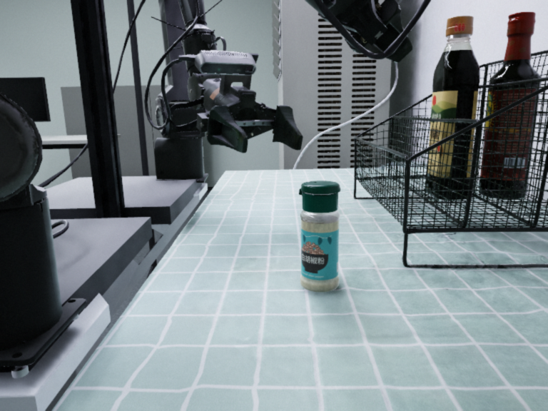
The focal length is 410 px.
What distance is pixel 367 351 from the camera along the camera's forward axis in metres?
0.293

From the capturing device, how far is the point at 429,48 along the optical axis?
3.958 ft

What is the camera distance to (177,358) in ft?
0.952

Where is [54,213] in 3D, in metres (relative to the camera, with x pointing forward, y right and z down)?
(0.590, -0.315, 0.012)

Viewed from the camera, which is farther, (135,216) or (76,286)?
(135,216)

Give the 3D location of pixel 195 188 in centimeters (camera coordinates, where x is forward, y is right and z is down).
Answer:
(80.7, -15.3, -3.3)

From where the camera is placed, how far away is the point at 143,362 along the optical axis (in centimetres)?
28.6

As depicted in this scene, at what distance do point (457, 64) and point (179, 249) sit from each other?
1.415 ft

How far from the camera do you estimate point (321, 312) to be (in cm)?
35.2

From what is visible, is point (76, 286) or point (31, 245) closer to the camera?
point (31, 245)

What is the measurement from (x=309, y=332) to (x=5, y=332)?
0.203 metres

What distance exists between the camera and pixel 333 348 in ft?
0.979

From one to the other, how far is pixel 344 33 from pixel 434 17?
1.065 meters

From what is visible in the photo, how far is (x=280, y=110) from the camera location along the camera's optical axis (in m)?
0.586

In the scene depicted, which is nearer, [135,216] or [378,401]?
[378,401]

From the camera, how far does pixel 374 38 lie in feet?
1.231

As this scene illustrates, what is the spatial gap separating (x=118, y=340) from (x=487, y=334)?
0.282 metres
